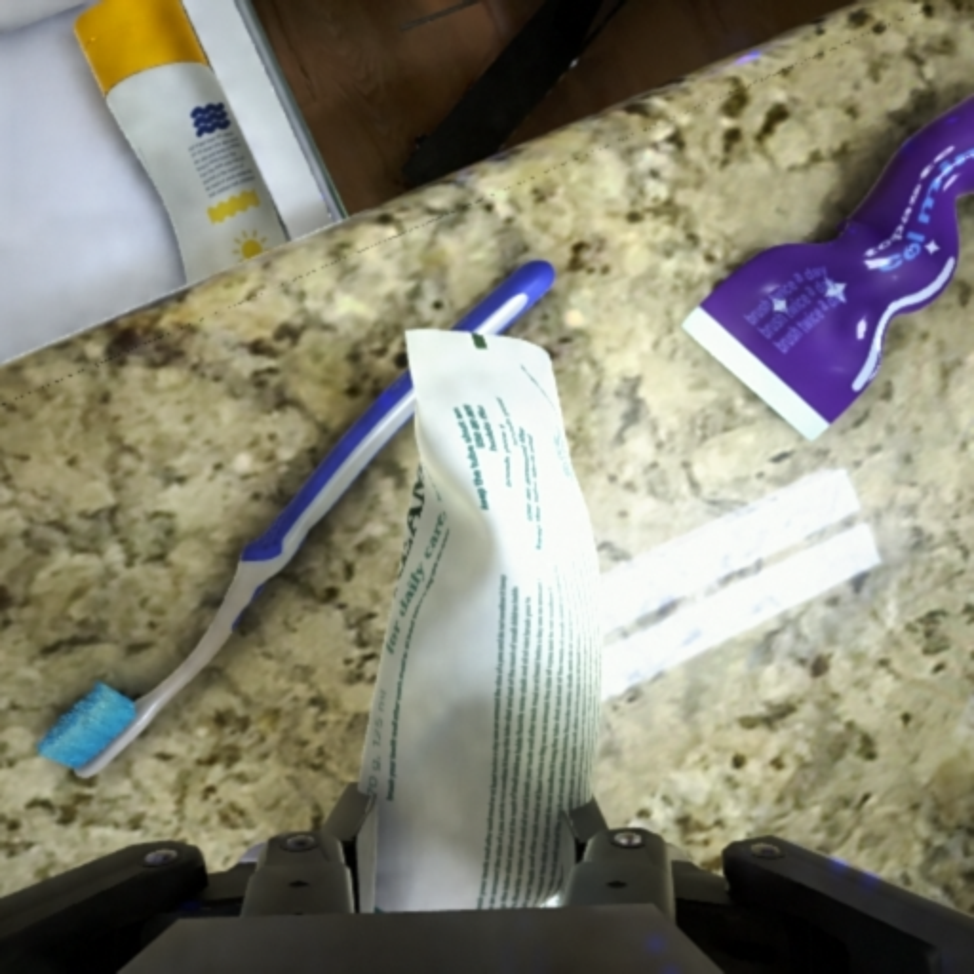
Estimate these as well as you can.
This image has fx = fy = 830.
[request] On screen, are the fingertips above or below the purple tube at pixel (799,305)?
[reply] below
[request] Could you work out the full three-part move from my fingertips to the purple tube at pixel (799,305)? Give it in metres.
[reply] 0.091 metres to the right, 0.126 metres up and 0.053 metres forward
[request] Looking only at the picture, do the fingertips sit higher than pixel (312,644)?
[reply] no
